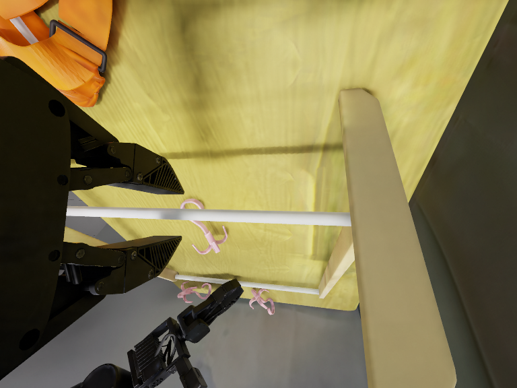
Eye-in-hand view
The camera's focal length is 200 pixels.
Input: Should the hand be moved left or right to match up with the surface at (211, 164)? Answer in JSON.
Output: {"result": "right"}
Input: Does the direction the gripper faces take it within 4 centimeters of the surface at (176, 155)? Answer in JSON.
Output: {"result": false}
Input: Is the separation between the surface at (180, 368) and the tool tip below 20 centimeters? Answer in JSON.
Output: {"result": false}
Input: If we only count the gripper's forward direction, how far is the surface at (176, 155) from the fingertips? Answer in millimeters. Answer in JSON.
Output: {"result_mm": 94}
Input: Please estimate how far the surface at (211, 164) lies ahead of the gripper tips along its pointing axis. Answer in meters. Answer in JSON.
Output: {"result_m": 0.099}
